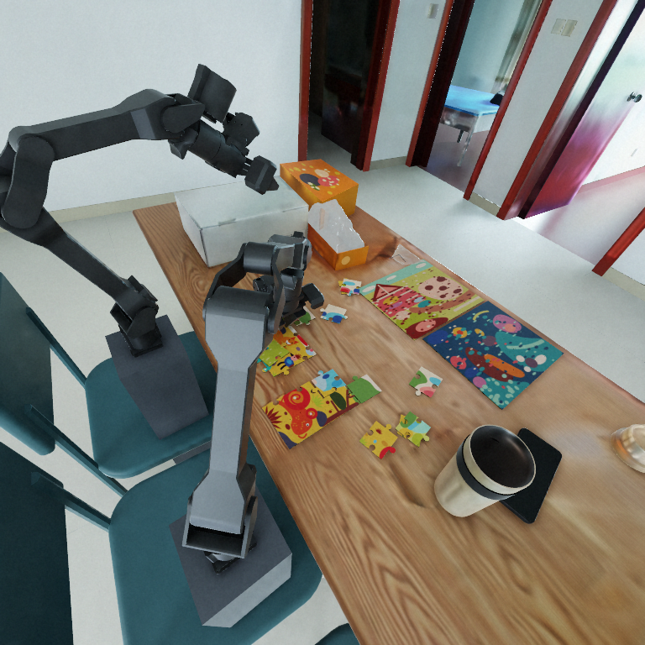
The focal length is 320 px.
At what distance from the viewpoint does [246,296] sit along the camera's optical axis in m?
0.360

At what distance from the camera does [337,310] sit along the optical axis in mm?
865

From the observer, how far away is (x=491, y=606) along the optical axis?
0.468 m

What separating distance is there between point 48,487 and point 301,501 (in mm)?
438

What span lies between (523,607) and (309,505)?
0.339 metres

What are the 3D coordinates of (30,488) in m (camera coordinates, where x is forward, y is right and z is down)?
(0.524, -0.472, 0.268)

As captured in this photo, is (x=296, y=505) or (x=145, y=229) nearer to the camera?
(x=296, y=505)

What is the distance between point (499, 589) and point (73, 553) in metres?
1.267

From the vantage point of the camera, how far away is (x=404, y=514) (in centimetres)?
54.2

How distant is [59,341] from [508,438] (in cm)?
197.0

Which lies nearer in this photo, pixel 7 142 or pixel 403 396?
pixel 7 142

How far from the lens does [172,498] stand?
31.36 inches

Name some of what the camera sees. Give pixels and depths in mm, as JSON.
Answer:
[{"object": "picture puzzle board", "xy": [494, 331], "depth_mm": 856}, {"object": "translucent plastic bag", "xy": [327, 224], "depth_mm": 990}, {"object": "animal jigsaw puzzle", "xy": [301, 423], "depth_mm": 635}, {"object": "orange box", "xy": [330, 257], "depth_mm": 987}]

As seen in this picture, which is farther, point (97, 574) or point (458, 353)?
point (97, 574)

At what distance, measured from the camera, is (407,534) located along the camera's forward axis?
0.522m

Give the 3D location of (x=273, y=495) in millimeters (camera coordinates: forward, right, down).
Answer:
(818, -124, 438)

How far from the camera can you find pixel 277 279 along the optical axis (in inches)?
15.17

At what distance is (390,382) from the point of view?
722 mm
